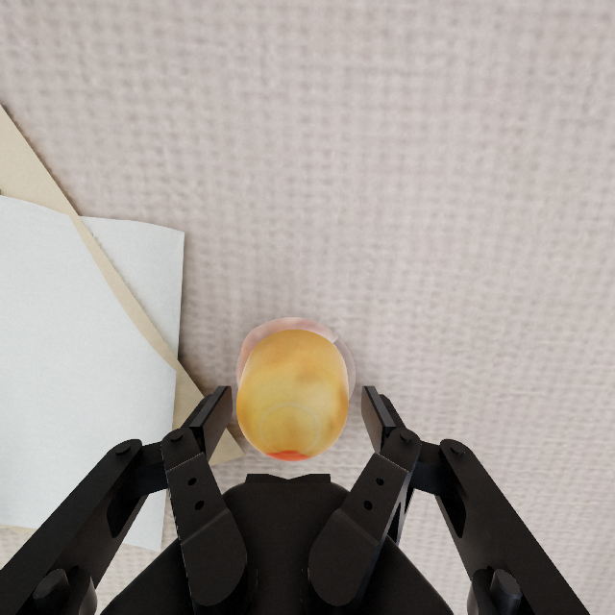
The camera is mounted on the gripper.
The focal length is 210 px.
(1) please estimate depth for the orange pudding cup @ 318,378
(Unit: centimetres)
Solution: 11.1 cm.
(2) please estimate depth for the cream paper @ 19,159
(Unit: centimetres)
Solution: 12.5 cm.
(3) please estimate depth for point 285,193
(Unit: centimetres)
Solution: 13.0 cm.
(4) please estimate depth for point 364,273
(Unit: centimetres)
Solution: 14.1 cm.
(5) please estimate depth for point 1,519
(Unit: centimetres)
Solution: 18.8 cm.
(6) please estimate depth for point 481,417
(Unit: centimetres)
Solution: 16.6 cm.
